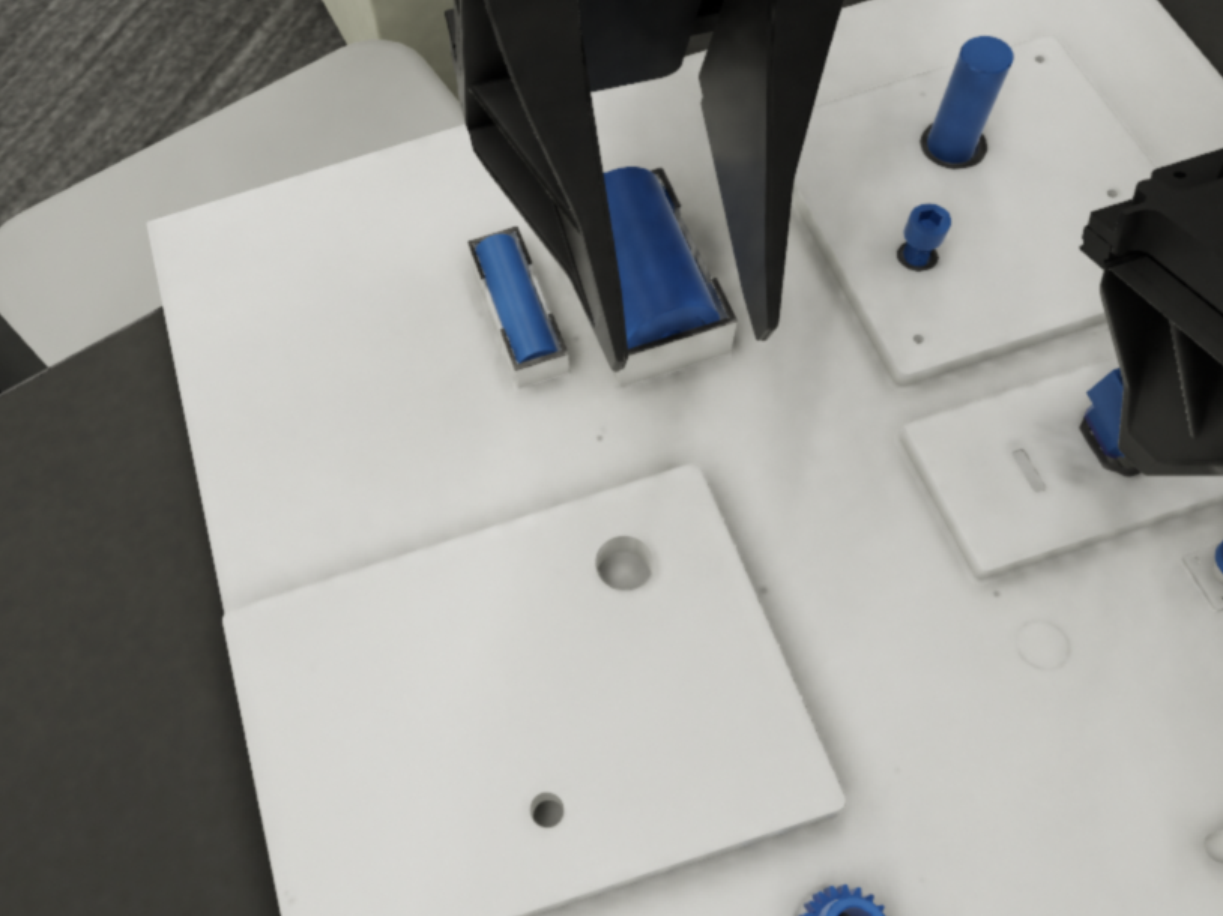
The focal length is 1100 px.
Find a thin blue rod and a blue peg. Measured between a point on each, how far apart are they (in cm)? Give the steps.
Thin blue rod: pixel (523, 322), depth ≈ 36.0 cm
Blue peg: pixel (974, 104), depth ≈ 35.2 cm
Gap across the image ≈ 16.0 cm
Depth gap = 36.0 − 35.2 = 0.8 cm
Straight-line distance = √(gap across the image² + depth gap²) = √(16.0² + 0.8²) = 16.0 cm
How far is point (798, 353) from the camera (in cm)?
36.0
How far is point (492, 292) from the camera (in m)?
0.371
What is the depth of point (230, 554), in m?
0.352
